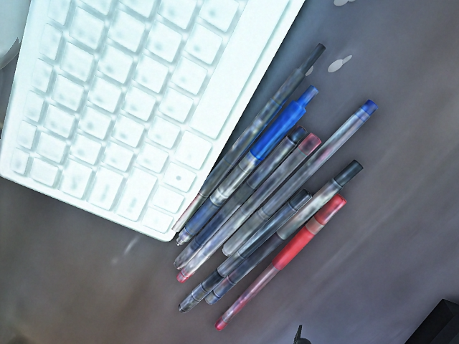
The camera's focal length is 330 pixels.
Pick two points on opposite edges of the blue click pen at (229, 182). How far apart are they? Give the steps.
True size ~ 14.2 cm
Edge pixels: (176, 243), (315, 87)
Size in pixels = sqrt((315 - 176)**2 + (243 - 87)**2) = 209 px
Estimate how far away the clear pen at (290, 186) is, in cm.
21.6
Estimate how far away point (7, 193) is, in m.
0.253
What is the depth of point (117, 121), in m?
0.201
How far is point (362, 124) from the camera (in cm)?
19.7
